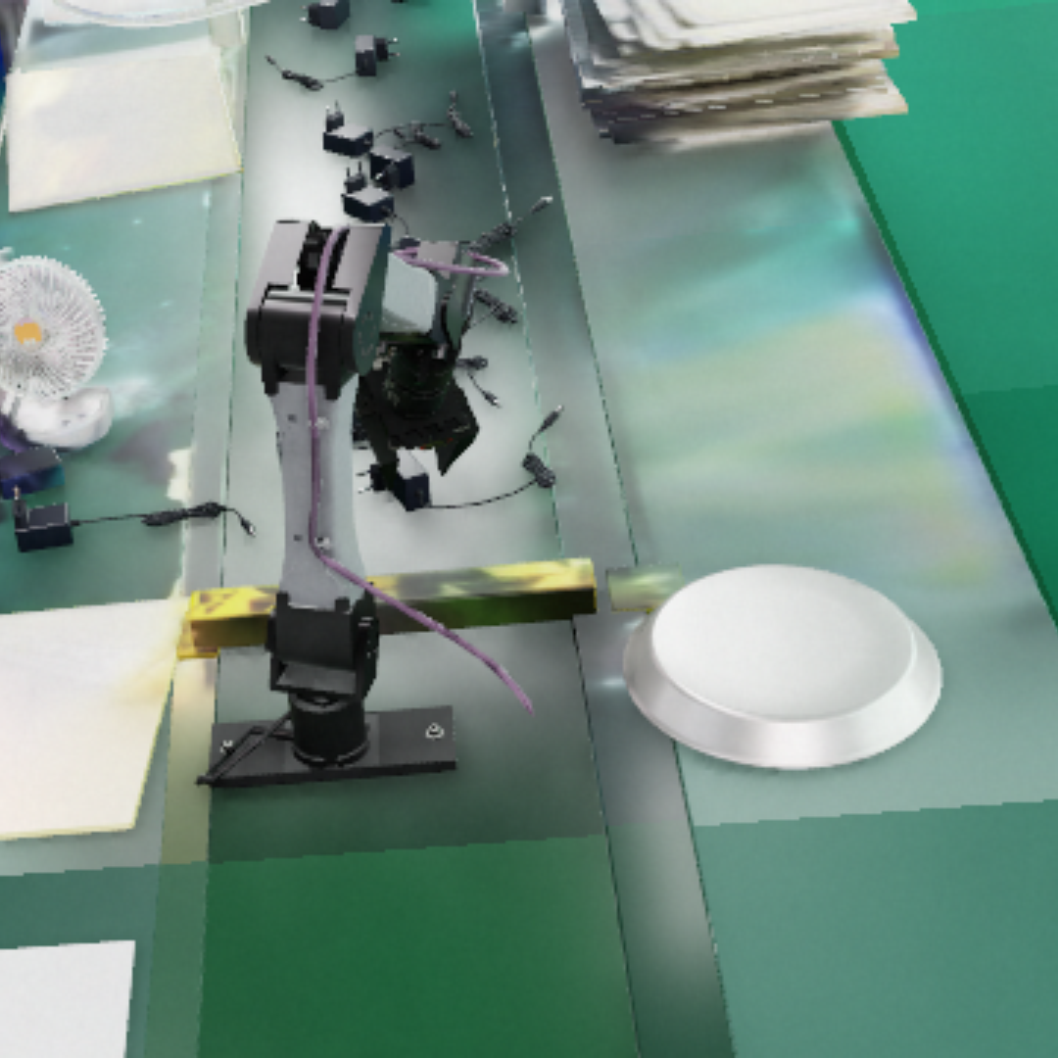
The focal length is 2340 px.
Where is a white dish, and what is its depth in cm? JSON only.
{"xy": [803, 645], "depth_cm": 197.2}
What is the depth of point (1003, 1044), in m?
1.640
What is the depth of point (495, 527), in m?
2.246
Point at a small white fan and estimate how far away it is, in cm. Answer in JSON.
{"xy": [42, 357], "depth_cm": 240.4}
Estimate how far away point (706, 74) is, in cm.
283.8
